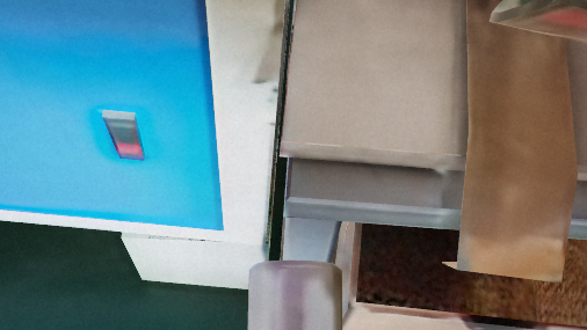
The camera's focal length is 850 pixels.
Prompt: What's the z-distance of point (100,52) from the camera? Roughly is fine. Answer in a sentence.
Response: The camera is separated from point (100,52) by 50 cm.

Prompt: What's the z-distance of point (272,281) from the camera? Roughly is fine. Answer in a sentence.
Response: The camera is separated from point (272,281) by 14 cm.

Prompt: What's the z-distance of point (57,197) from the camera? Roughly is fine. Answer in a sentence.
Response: The camera is separated from point (57,197) by 77 cm.

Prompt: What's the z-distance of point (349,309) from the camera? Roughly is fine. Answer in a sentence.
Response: The camera is separated from point (349,309) by 56 cm.

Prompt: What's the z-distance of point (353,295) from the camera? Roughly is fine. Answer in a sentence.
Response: The camera is separated from point (353,295) by 56 cm.

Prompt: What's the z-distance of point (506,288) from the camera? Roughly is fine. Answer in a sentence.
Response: The camera is separated from point (506,288) by 86 cm.

